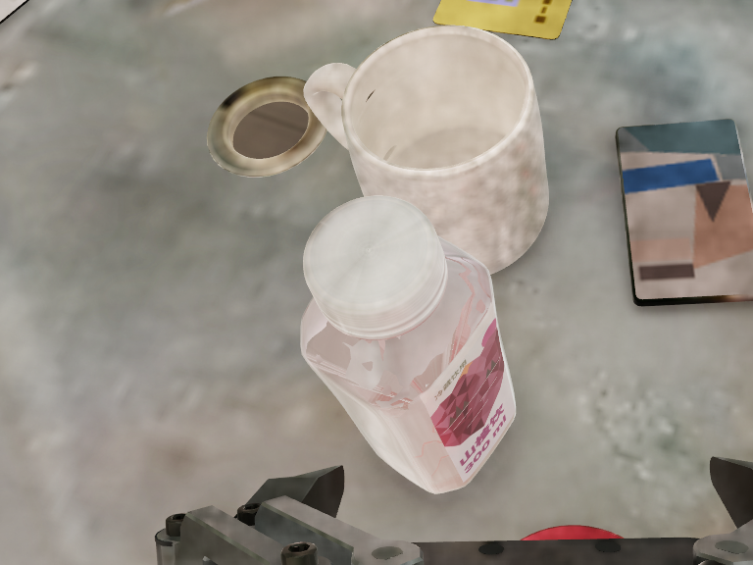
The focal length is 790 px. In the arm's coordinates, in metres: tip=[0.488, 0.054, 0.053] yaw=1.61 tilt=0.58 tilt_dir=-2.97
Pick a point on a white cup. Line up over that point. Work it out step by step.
White cup: at (433, 125)
Where the gripper would land: (539, 536)
Offset right in the picture: about -0.043 m
Offset up in the picture: about 0.214 m
Picture right, in the arm's axes = (cos(yaw), sin(yaw)) = (cos(1.61), sin(1.61)) = (-0.039, 0.999)
Picture up, in the arm's axes = (-sin(yaw), cos(yaw)) = (-0.999, -0.039)
Move = offset right * picture right + offset up * picture up = -0.043 * (-0.039, 0.999) + 0.214 * (-0.999, -0.039) = (-0.212, -0.051) m
Goal = tip + move = (0.488, 0.054) + (-0.212, -0.051) = (0.276, 0.003) m
Distance to move = sqrt((-0.212)^2 + (-0.051)^2) = 0.218 m
Lined up already (within 0.02 m)? 0.218 >= 0.02, so no
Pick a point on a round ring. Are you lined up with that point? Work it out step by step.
Round ring: at (271, 167)
Where the gripper would land: (539, 536)
Offset right in the picture: about -0.142 m
Offset up in the picture: about 0.213 m
Picture right, in the arm's axes = (cos(yaw), sin(yaw)) = (cos(1.61), sin(1.61)) = (-0.039, 0.999)
Picture up, in the arm's axes = (-sin(yaw), cos(yaw)) = (-0.999, -0.039)
Move = offset right * picture right + offset up * picture up = -0.142 * (-0.039, 0.999) + 0.213 * (-0.999, -0.039) = (-0.207, -0.150) m
Goal = tip + move = (0.488, 0.054) + (-0.207, -0.150) = (0.281, -0.096) m
Distance to move = sqrt((-0.207)^2 + (-0.150)^2) = 0.256 m
Lined up (within 0.02 m)? 0.256 >= 0.02, so no
